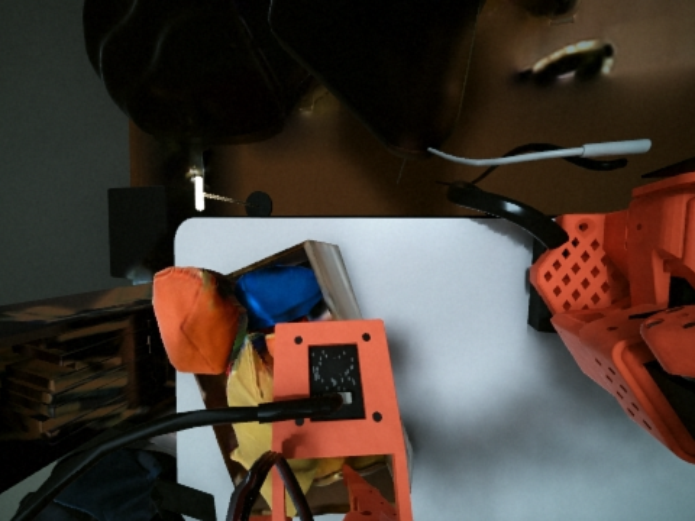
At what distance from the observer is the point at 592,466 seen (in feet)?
0.793

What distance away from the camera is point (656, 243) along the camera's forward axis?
15.9 cm

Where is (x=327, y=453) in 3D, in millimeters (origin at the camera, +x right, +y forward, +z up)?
(-8, 95, -65)

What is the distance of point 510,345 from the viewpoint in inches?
9.77

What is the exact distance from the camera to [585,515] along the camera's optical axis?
0.245 metres

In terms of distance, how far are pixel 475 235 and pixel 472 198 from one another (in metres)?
0.038

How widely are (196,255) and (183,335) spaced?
0.153 m

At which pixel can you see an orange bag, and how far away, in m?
[187, 306], 0.176 m

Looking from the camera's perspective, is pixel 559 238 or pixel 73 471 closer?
pixel 73 471

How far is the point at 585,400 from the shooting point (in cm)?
24.0

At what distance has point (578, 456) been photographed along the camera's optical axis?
243 millimetres

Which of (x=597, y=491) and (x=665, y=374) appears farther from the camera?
(x=597, y=491)

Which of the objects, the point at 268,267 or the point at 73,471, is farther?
the point at 268,267

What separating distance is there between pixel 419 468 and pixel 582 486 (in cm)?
12.0

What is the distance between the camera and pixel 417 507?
10.78 inches

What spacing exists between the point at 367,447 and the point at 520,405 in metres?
0.208

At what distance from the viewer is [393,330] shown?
0.880 ft

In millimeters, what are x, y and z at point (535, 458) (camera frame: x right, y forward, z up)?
(147, 250, -160)
